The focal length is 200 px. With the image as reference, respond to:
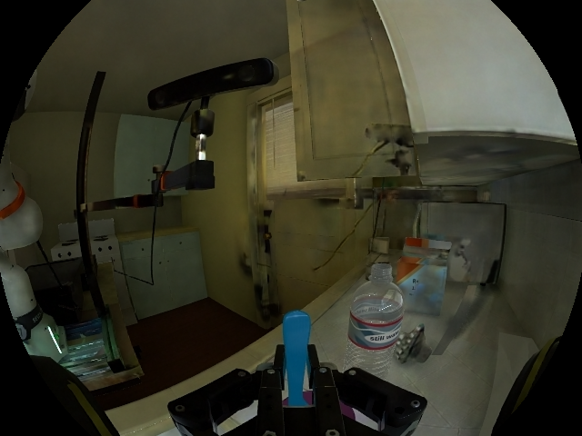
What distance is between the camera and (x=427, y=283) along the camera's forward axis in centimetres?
38.0

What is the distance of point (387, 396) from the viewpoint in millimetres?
69

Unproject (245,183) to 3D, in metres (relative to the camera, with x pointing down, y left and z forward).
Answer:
(-0.293, 0.386, 1.705)

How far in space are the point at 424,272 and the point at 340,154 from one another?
1.408 ft

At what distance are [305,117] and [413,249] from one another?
21.37 inches

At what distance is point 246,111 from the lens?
1.639 m

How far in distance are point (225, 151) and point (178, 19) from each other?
4.291 feet

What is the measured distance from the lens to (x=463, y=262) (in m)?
0.454

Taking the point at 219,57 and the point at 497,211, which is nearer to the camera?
the point at 497,211

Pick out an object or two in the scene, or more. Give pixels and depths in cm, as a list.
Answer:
- water bottle (367, 333): 20.3 cm
- blue plastic knife (298, 322): 15.3 cm
- grey rectangular panel (476, 265): 42.3 cm

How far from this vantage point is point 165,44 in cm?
93.0

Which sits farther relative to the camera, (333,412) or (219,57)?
(219,57)

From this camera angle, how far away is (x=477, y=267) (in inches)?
16.57

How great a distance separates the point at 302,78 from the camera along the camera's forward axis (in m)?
0.636

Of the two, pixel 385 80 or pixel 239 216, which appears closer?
pixel 385 80

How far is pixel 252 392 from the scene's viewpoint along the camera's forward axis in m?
0.092

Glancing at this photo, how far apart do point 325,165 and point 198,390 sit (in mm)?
647

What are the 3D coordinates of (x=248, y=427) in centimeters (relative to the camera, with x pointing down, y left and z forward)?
(9.6, 1.9, 5.6)
